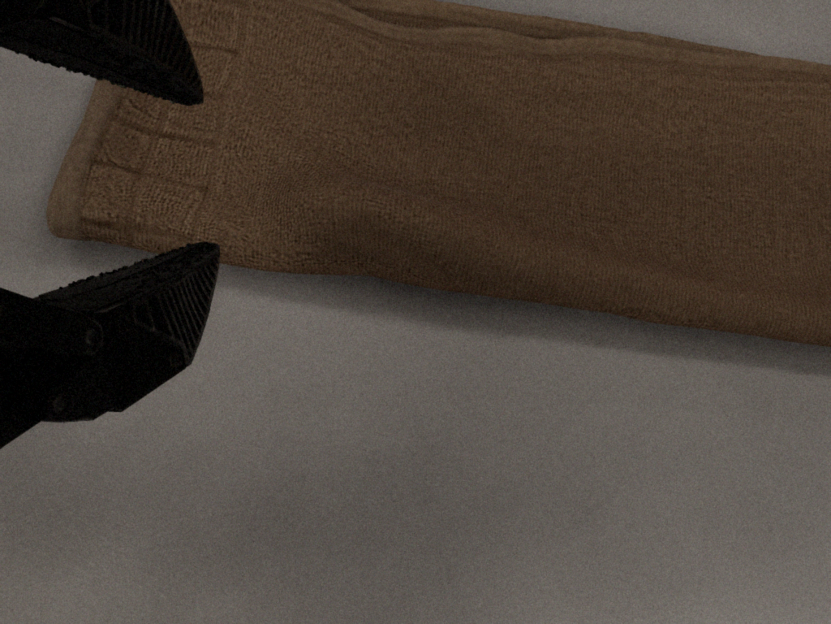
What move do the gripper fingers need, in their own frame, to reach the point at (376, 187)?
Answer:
53 mm to the right, 5 mm down, 65 mm forward
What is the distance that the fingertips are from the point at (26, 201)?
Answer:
146 mm
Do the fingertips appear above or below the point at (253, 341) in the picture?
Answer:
above
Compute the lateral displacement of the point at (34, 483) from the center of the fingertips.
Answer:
99 mm to the left
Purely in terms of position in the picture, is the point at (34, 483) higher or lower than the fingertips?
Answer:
lower
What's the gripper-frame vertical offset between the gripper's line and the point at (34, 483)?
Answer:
136 mm down
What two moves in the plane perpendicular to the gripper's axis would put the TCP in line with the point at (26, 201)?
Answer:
128 mm to the left, 13 mm down
